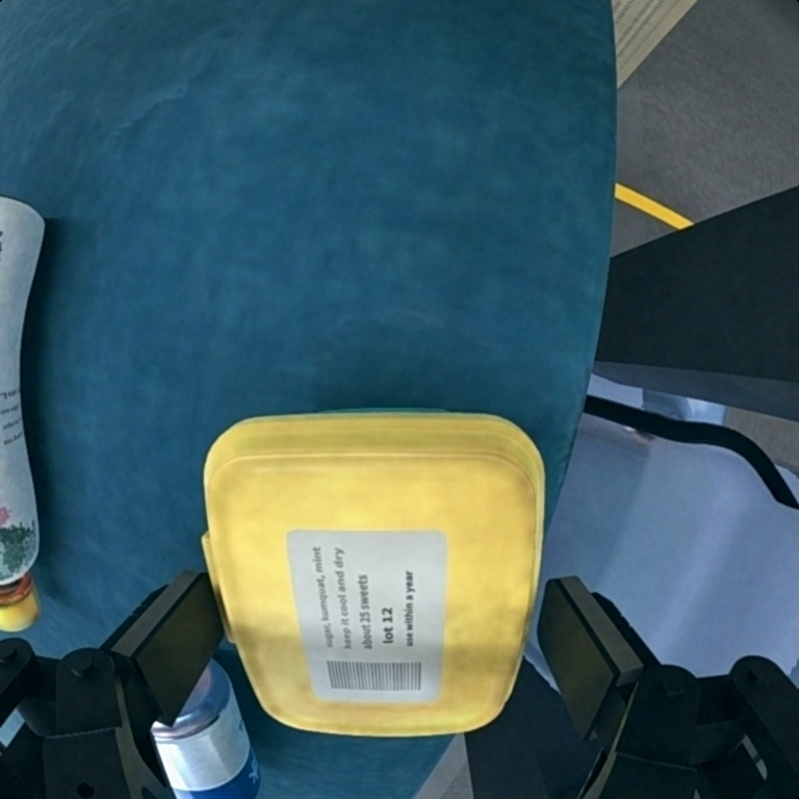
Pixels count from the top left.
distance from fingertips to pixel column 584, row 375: 10.7 cm
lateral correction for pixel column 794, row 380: right
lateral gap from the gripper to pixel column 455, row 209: right by 2.6 cm
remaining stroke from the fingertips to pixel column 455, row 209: 5.2 cm
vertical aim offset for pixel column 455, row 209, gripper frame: up by 11.6 cm
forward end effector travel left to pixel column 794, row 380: 5.7 cm
